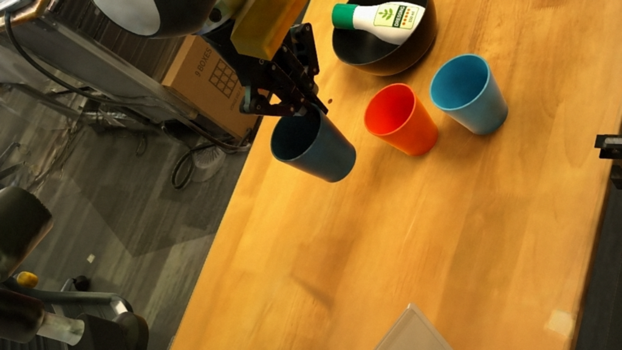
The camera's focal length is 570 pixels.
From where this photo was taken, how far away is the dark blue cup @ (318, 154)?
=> 63.5 cm
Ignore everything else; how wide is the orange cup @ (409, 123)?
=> 7.1 cm
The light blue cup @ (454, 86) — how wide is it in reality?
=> 7.4 cm
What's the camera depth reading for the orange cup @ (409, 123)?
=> 70.5 cm
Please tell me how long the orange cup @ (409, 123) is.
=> 10.4 cm
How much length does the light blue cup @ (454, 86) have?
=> 10.4 cm
